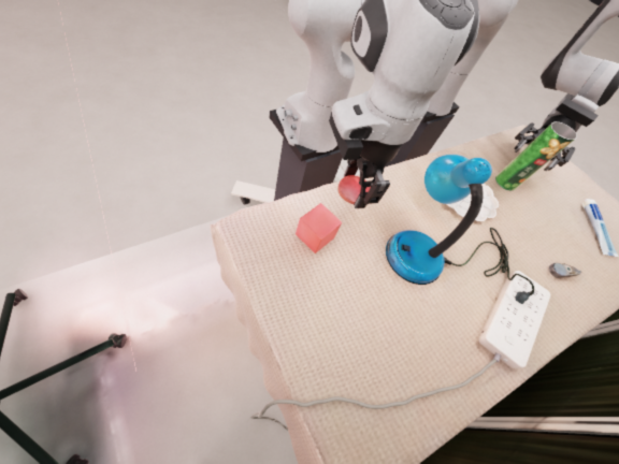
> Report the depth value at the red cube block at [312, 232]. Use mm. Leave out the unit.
674
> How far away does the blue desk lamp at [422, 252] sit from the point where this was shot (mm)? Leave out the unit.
752
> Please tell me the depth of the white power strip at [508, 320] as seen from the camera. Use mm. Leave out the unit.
698
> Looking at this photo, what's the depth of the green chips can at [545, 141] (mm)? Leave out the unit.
836
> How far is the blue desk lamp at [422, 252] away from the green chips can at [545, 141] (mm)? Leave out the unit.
458
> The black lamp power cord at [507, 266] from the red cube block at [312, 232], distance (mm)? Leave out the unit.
523
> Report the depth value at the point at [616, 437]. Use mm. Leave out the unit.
647
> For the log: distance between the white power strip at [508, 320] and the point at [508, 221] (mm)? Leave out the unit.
331
